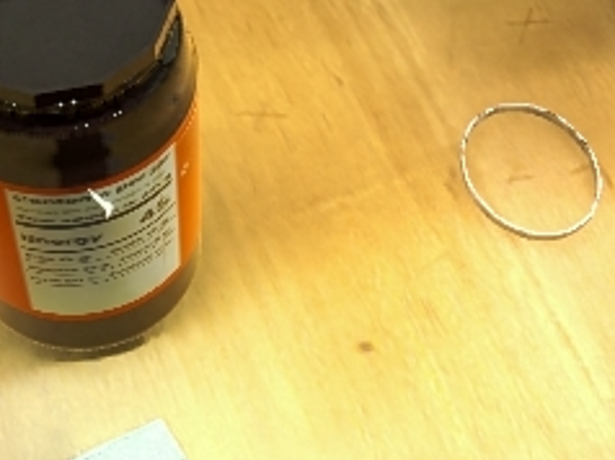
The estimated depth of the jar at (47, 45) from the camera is 33.3 centimetres.
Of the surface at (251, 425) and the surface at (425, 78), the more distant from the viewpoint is the surface at (425, 78).
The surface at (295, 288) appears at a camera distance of 44.3 centimetres.
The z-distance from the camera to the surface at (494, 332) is 43.9 centimetres.
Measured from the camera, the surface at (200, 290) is 44.1 centimetres away.
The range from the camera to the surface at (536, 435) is 42.3 centimetres.
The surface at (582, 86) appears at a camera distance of 49.0 centimetres.
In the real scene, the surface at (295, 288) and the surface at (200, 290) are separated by 3.0 centimetres, point to point.
